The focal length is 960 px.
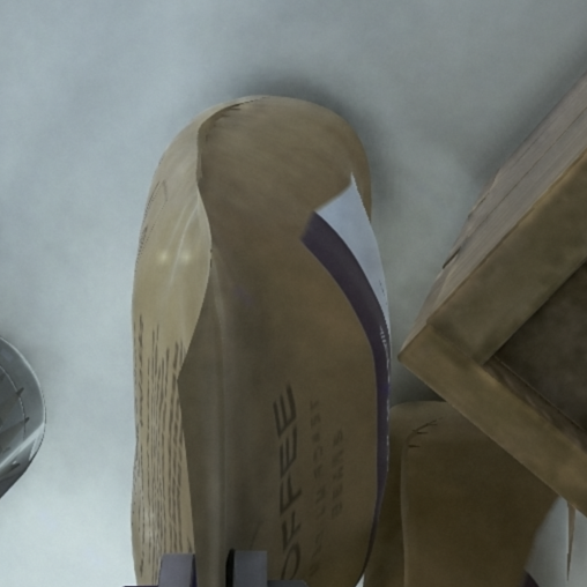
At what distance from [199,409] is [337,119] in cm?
18.7

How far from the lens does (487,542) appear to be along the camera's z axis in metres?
0.232

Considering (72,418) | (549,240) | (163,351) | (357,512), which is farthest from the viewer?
(72,418)

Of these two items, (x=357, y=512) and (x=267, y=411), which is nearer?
(x=267, y=411)

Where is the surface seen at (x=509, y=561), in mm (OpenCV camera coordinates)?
(51, 63, 230)

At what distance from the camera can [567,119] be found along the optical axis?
0.200 m

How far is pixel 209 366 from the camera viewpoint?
0.345 feet

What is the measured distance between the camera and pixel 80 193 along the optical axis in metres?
0.320

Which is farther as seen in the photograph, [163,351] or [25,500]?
[25,500]

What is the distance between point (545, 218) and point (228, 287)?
48 millimetres

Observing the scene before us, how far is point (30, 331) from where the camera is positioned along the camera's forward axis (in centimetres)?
34.3

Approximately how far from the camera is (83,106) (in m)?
0.310

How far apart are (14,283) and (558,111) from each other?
19.8 cm

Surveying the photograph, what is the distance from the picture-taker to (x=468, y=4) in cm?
26.7

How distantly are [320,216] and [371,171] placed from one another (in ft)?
0.283

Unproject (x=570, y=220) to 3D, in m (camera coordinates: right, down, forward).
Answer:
(0.040, -0.011, 0.141)

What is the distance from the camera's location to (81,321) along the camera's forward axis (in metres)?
0.336

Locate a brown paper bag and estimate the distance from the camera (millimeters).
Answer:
[247, 350], 153 millimeters
